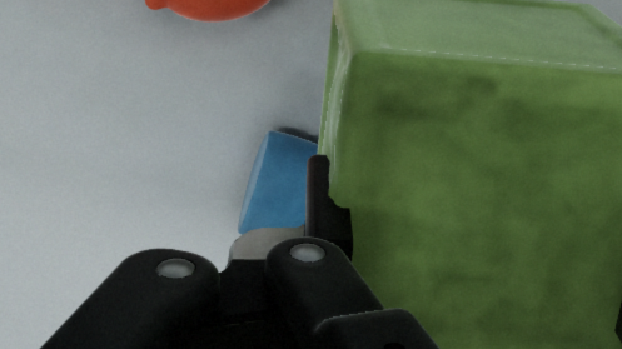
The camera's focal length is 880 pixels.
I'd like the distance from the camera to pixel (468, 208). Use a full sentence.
Seen from the camera, pixel (468, 208) lies at a depth of 14.5 centimetres.
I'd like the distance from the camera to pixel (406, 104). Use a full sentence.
Seen from the camera, pixel (406, 104) lies at a depth of 13.6 centimetres.
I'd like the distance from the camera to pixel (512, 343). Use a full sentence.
Seen from the camera, pixel (512, 343) lies at a depth of 15.6 centimetres.
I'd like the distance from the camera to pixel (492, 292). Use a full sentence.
Seen from the camera, pixel (492, 292) lies at a depth of 15.2 centimetres.
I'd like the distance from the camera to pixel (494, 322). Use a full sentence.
Seen from the camera, pixel (494, 322) lies at a depth of 15.5 centimetres.
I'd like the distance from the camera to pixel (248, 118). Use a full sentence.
Seen from the camera, pixel (248, 118) lies at a depth of 38.2 centimetres.
